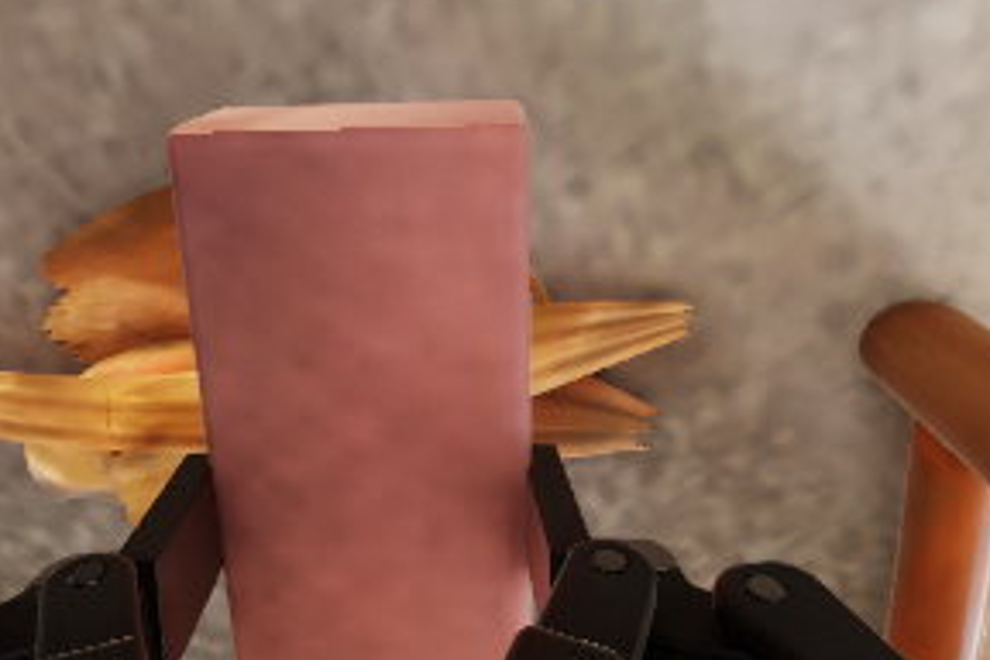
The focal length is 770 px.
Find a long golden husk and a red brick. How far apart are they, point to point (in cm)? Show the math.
Long golden husk: at (15, 417), depth ≈ 29.1 cm
Red brick: at (386, 568), depth ≈ 14.6 cm
Difference across the image ≈ 14.4 cm
Depth difference = 29.1 − 14.6 = 14.5 cm
Distance = √(difference across the image² + depth difference²) = √(14.4² + 14.5²) = 20.4 cm
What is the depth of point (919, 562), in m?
0.273
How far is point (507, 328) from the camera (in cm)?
12.9
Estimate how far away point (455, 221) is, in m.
0.125
